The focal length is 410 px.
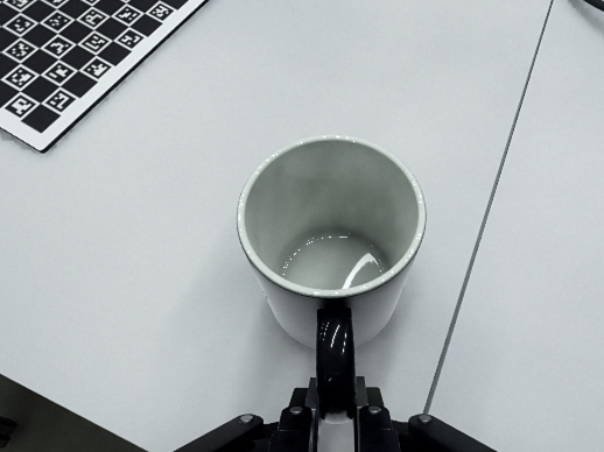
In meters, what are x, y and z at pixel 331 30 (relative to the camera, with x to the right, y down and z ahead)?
(0.028, -0.175, 0.364)

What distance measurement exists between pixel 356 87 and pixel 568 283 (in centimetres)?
21.5

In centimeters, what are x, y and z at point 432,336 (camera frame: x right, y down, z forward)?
(8.1, 6.8, 24.2)

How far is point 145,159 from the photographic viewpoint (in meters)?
0.32

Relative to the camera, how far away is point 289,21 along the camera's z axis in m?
0.37

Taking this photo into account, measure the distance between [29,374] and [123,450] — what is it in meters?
0.79

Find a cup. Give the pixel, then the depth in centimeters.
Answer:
[306,205], 23.9 centimeters

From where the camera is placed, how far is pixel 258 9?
382 millimetres

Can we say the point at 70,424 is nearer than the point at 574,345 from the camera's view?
No

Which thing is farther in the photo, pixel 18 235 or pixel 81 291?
pixel 18 235

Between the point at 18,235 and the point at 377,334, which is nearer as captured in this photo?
the point at 377,334

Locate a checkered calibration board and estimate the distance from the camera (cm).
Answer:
(29, 30), 36.4 cm

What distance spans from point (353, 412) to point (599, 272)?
0.20 meters

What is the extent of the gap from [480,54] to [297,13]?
0.17m

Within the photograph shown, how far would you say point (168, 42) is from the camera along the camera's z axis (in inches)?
14.57

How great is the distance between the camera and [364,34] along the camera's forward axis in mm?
359

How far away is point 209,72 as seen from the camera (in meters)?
0.35

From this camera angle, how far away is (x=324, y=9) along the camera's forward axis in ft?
1.24

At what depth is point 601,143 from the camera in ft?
0.96
